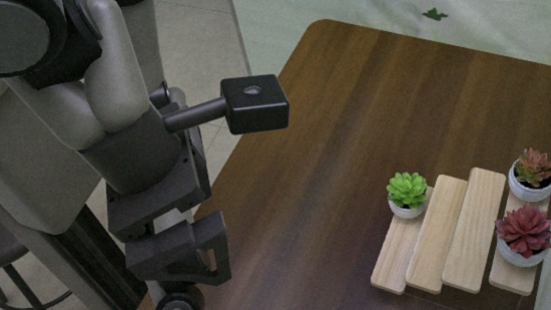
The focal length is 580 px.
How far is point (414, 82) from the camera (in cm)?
123.1
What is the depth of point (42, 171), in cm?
80.9
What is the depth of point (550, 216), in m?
1.01
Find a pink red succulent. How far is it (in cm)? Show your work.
Position in the image: (528, 240)
Edges: (516, 211), (536, 264)
Size in pixels = sqrt((536 - 516)**2 + (264 - 211)**2) = 57 px
Real size ~ 6.9 cm
Distance = focal length * real size / size in pixels = 580 * 6.9 / 57 = 70.2 cm
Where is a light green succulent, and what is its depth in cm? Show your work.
Position in the image: (405, 199)
Edges: (406, 172), (406, 218)
Size in pixels = 218 - 172 = 46 px
Real size ~ 7.4 cm
Distance = focal length * real size / size in pixels = 580 * 7.4 / 46 = 93.3 cm
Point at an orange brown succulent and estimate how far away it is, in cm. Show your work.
Position in the image: (536, 180)
Edges: (519, 197), (546, 155)
Size in pixels = sqrt((546 - 519)**2 + (197 - 155)**2) = 50 px
Real size ~ 6.8 cm
Distance = focal length * real size / size in pixels = 580 * 6.8 / 50 = 78.9 cm
